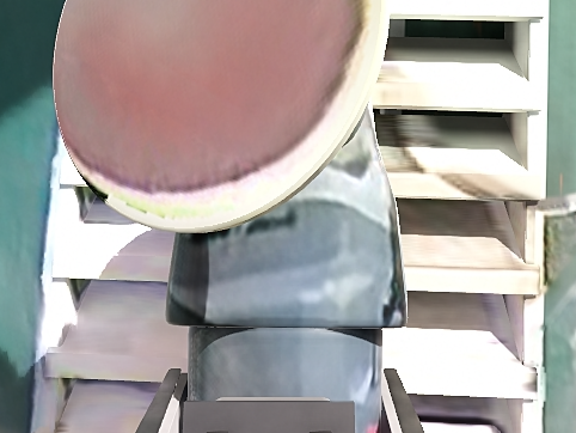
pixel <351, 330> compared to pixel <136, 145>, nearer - pixel <136, 145>
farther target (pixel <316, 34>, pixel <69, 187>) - pixel <69, 187>
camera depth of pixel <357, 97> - 4.5 inches
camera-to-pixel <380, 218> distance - 6.7 inches
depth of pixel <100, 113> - 5.7 inches
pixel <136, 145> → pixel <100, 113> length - 0.6 inches
